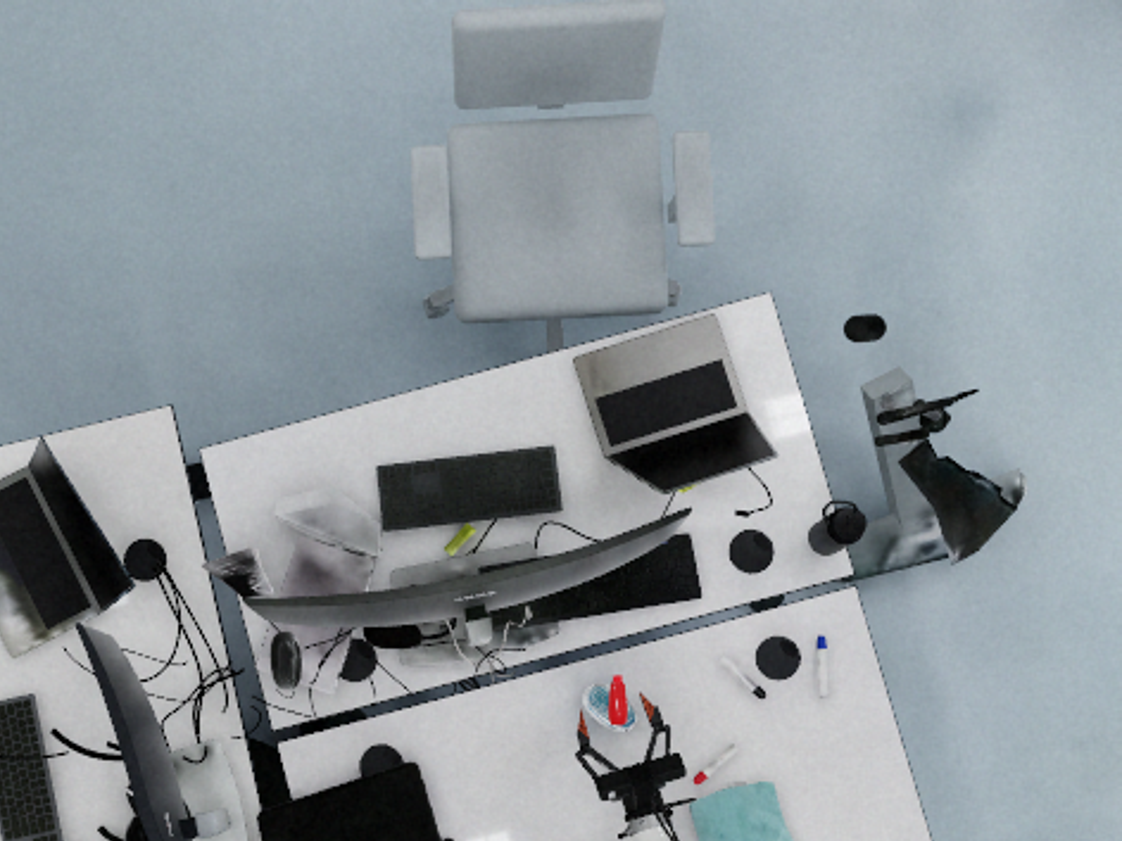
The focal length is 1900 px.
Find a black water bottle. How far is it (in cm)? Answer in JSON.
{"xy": [835, 533], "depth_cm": 359.2}
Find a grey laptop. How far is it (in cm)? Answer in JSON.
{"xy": [43, 564], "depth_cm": 398.2}
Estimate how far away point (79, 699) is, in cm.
396.3
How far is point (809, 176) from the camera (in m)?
4.698
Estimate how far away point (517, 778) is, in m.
3.838
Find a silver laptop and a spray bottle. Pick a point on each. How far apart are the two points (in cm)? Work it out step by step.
Silver laptop: pixel (664, 416), depth ≈ 386.7 cm
Spray bottle: pixel (616, 702), depth ≈ 357.1 cm
Difference across the image ≈ 57.6 cm
Depth difference = 386.7 − 357.1 = 29.6 cm
Total distance = √(difference across the image² + depth difference²) = √(57.6² + 29.6²) = 64.8 cm
